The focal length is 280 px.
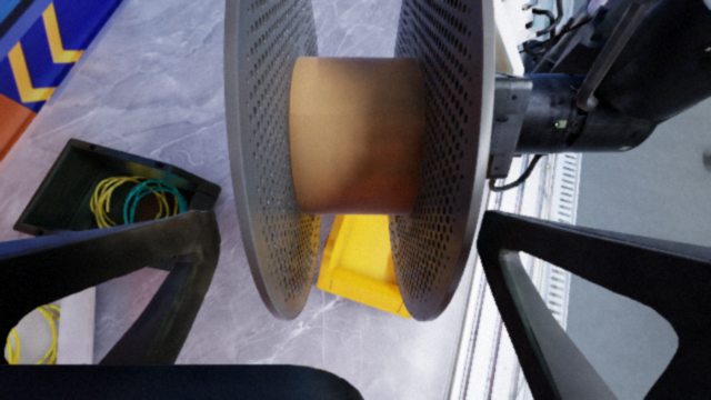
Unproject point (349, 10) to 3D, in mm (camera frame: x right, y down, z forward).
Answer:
(-11, -353, 525)

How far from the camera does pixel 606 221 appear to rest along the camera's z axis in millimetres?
416

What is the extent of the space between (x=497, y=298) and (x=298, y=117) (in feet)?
0.337

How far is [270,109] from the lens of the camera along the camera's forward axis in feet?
0.323

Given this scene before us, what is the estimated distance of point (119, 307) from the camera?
0.369m

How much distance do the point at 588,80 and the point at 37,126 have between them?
0.709 metres

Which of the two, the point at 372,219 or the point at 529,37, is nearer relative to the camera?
the point at 529,37

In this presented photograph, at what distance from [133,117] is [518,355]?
57.6cm

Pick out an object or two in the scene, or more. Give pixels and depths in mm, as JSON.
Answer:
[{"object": "grey round spool", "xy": [296, 175], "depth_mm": 131}, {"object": "teal cable", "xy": [181, 200], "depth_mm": 368}, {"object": "yellow cable", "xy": [99, 210], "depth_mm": 346}]

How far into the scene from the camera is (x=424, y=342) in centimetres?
36.5

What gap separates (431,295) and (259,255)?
6.9cm

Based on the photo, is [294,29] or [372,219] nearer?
[294,29]

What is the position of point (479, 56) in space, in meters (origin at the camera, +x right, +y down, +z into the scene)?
(0.032, -0.037, 0.072)

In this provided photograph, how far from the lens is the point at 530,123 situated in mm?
194

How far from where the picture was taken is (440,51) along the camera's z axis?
10.4cm

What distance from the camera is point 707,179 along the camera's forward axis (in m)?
0.435

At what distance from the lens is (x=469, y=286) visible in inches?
15.26
